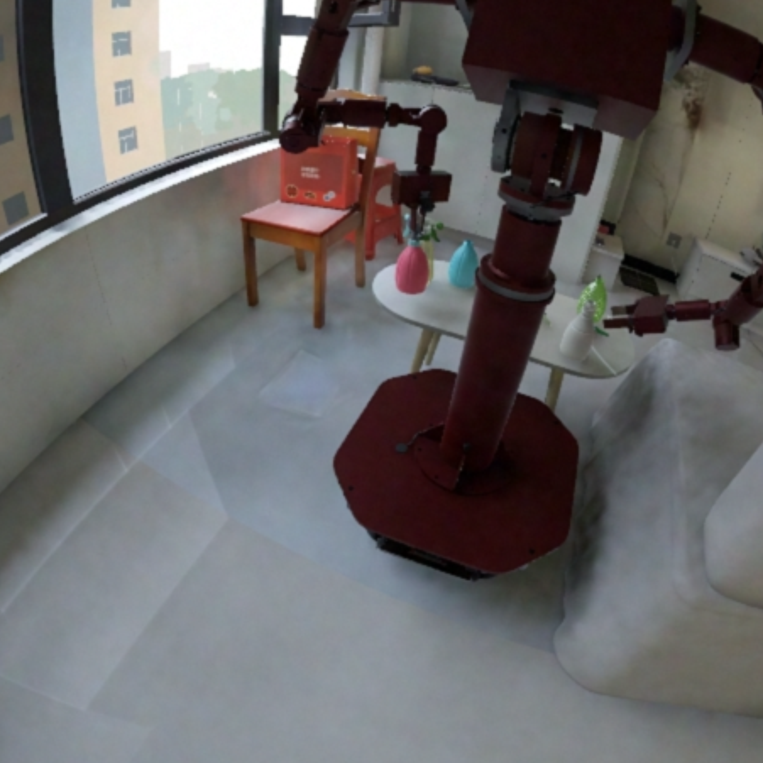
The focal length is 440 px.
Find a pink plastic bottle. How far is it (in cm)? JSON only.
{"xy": [418, 269], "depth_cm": 112.1}
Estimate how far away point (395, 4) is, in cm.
163.8
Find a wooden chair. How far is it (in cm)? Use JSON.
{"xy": [271, 227], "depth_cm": 159.7}
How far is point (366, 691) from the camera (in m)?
0.797
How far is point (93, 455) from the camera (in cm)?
116.3
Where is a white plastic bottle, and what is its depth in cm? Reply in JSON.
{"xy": [577, 345], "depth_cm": 105.2}
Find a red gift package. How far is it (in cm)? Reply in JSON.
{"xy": [335, 190], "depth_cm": 166.2}
